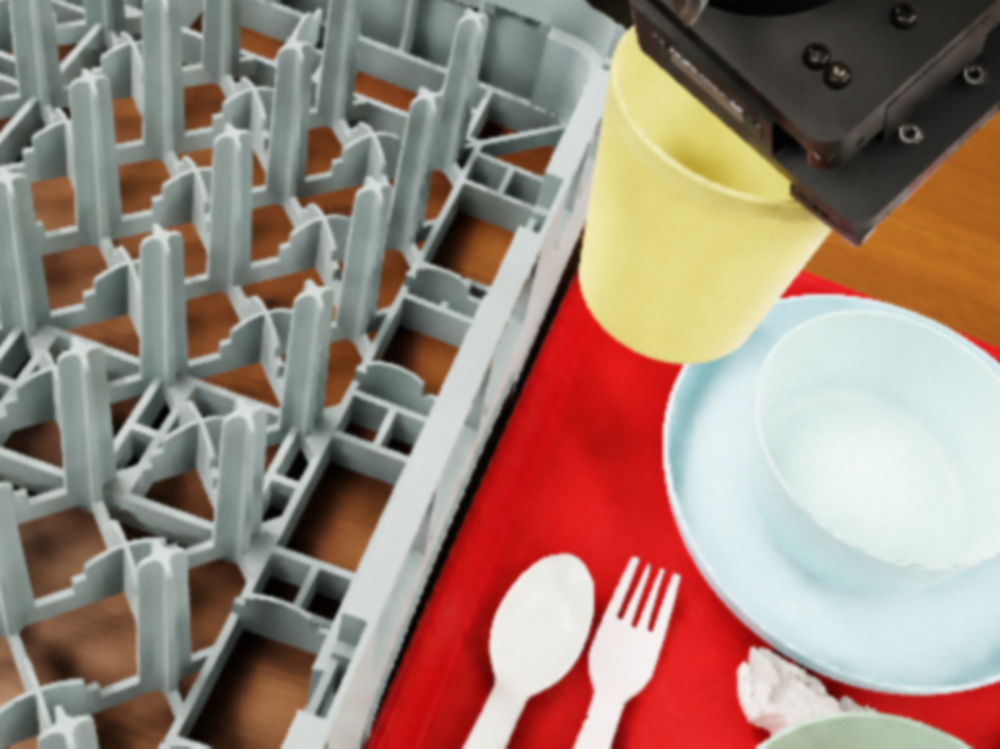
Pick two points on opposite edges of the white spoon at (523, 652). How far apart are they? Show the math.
True span ≈ 2.9 cm
Edges: (490, 643), (570, 666)
Apparent span = √((570 - 490)² + (666 - 643)²) = 83 px
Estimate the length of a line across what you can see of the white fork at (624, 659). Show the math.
True span ≈ 2.5 cm
Edges: (590, 648), (654, 669)
Apparent span = √((654 - 590)² + (669 - 648)²) = 67 px
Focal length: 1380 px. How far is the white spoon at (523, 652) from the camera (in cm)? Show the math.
Depth = focal length · true span / apparent span = 1380 · 2.9 / 83 = 48.2 cm
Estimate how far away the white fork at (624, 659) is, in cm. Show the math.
Depth = focal length · true span / apparent span = 1380 · 2.5 / 67 = 51.5 cm
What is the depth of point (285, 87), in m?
0.530
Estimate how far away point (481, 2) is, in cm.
61.6
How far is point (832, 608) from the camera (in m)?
0.539
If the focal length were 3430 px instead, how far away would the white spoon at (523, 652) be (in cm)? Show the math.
Depth = focal length · true span / apparent span = 3430 · 2.9 / 83 = 119.8 cm
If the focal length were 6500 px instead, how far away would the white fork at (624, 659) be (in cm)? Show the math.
Depth = focal length · true span / apparent span = 6500 · 2.5 / 67 = 242.5 cm
